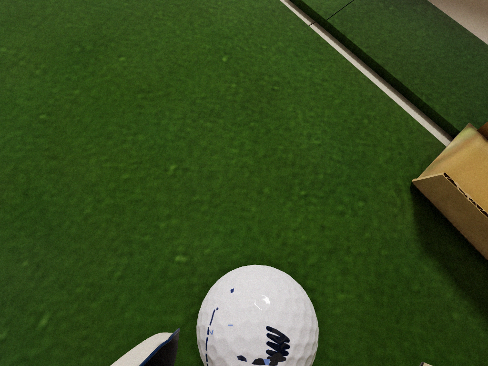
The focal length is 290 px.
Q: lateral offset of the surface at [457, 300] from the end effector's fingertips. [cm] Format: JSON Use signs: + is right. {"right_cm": 9.9}
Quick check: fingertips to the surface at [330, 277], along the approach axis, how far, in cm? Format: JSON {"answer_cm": 3.9}
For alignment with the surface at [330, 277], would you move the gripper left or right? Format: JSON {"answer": "right"}
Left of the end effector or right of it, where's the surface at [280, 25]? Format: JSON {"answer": "right"}
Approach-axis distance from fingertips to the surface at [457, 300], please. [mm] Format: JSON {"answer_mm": 34}
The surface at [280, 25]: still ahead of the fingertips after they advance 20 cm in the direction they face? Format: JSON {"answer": false}
